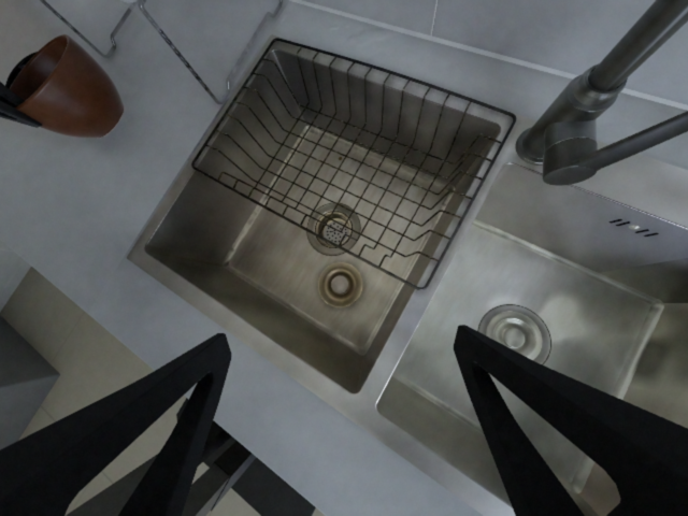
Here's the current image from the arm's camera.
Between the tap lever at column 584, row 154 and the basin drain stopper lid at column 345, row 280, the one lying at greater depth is the basin drain stopper lid.
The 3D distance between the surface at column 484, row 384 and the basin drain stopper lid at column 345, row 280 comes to 377 millimetres.
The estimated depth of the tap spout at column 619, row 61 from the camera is 183 millimetres.
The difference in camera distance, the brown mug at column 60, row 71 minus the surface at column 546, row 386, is 185 millimetres.
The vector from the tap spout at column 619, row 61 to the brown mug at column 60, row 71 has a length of 501 millimetres.
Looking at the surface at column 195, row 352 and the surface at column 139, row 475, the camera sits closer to the surface at column 195, row 352.
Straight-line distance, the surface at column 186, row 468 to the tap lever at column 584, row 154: 347 millimetres.
